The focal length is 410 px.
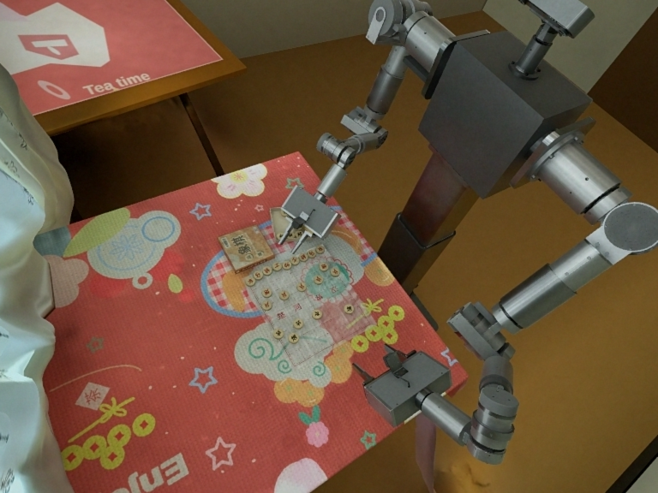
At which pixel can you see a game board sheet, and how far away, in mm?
[335, 300], 1156 mm

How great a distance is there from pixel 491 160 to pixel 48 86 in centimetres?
146.6

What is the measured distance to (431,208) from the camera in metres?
1.211

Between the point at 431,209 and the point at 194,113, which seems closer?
the point at 431,209

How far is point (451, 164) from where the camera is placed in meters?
1.060

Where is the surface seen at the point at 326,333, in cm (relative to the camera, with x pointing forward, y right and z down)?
(109.8, -0.6, 23.5)

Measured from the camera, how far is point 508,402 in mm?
616

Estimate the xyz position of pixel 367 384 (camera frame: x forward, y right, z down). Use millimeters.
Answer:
(799, 75, 272)

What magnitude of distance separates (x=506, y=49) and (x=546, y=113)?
8.52 inches

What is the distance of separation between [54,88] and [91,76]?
0.423ft

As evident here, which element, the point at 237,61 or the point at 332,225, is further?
the point at 237,61

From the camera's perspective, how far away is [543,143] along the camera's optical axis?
32.57 inches

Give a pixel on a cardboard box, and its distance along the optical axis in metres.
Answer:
(256,251), 1.181 metres

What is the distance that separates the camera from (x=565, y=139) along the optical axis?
2.755 ft

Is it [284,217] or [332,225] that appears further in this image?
[284,217]

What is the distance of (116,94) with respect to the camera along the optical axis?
4.735ft

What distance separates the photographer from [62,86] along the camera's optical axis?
1420mm

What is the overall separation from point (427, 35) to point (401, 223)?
1.850 ft

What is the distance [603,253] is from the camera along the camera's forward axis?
0.790 meters
